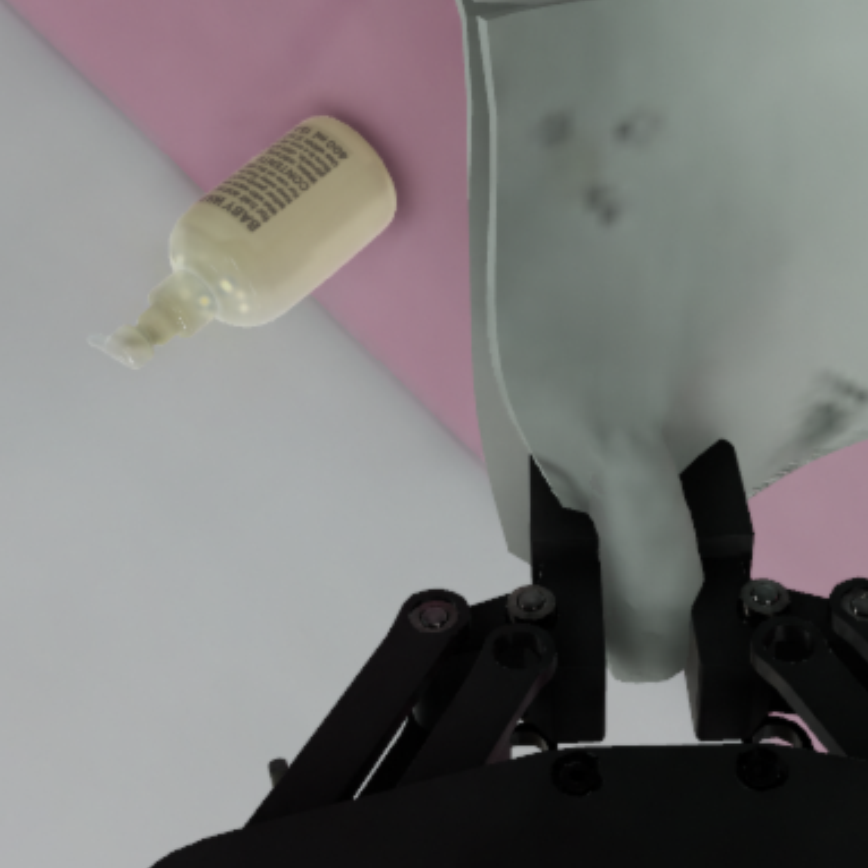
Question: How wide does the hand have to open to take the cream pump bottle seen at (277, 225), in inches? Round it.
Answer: 3 in

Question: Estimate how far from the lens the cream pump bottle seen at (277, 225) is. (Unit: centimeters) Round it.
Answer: 66 cm

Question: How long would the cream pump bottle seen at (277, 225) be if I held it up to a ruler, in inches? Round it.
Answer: 5 in

